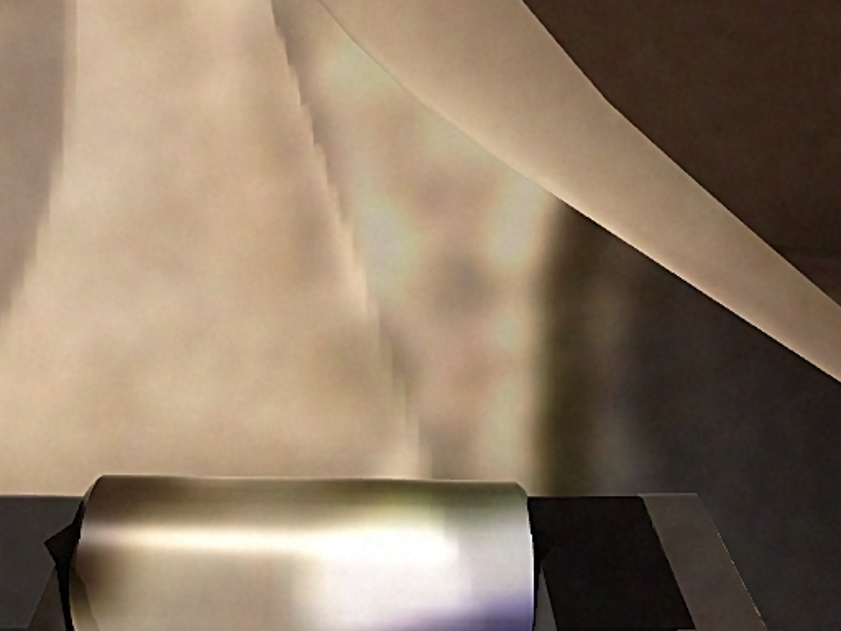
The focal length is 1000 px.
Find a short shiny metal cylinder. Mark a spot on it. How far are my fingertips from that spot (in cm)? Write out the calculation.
Where the fingertips would meet: at (309, 545), depth ≈ 8.9 cm
Short shiny metal cylinder: at (404, 590), depth ≈ 7.8 cm
Forward = object depth - fingertip depth = 7.8 - 8.9 = -1.1 cm
Right of the fingertips ≈ 0.8 cm
Down from the fingertips ≈ 0.0 cm
Distance = sqrt(forward^2 + right^2 + down^2) = sqrt((-1.1)^2 + 0.8^2 + 0.0^2) = 1.4 cm
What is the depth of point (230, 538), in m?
0.079
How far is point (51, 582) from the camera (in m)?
0.074
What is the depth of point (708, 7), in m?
0.089
